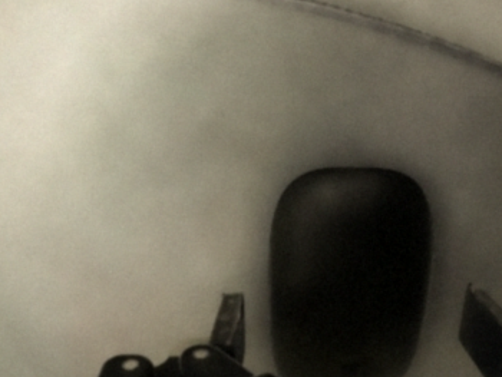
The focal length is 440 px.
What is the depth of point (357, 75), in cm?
16.9
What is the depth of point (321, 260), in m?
0.162
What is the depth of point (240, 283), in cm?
19.6
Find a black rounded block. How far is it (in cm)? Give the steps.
Position in the image: (332, 334)
Edge pixels: (268, 281), (431, 281)
Apparent size = 431 - 268 = 163 px
Actual size ≈ 6.6 cm
Depth = focal length × actual size / apparent size = 440 × 6.6 / 163 = 17.8 cm
